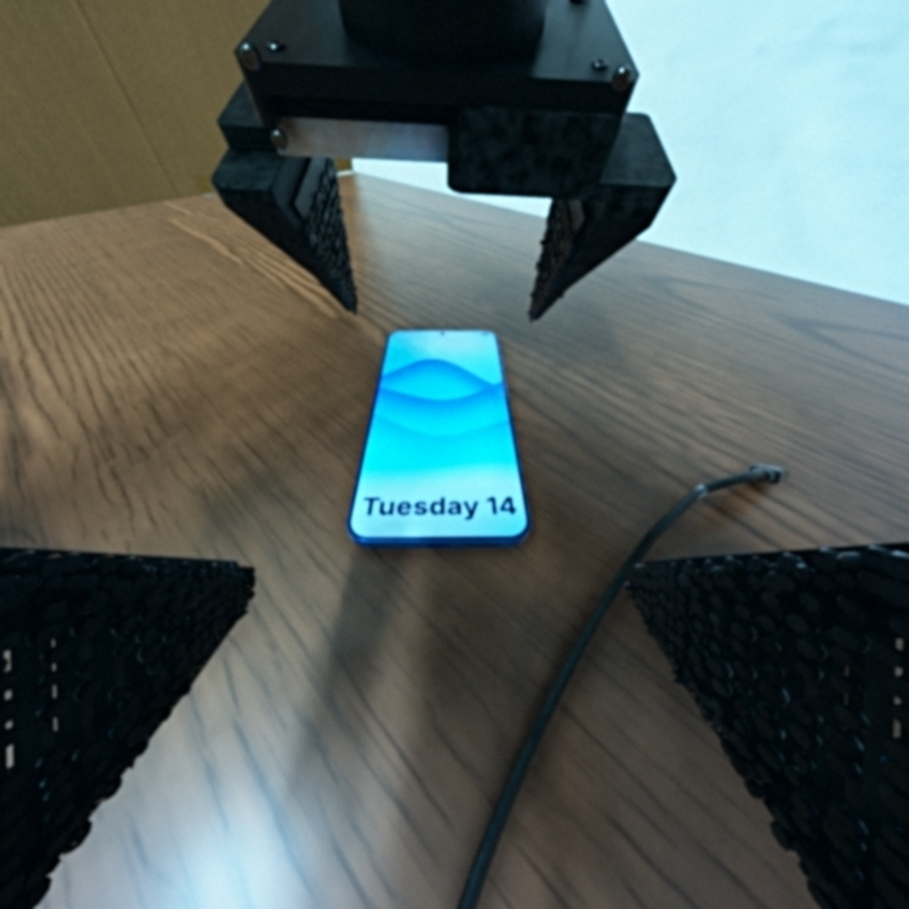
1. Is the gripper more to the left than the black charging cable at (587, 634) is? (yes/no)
yes
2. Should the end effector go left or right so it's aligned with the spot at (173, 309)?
left
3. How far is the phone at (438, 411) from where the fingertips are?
11cm
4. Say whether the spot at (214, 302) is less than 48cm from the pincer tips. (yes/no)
yes
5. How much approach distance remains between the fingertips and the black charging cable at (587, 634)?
2cm
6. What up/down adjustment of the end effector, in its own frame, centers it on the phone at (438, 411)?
up by 5cm
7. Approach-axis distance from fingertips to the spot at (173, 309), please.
19cm
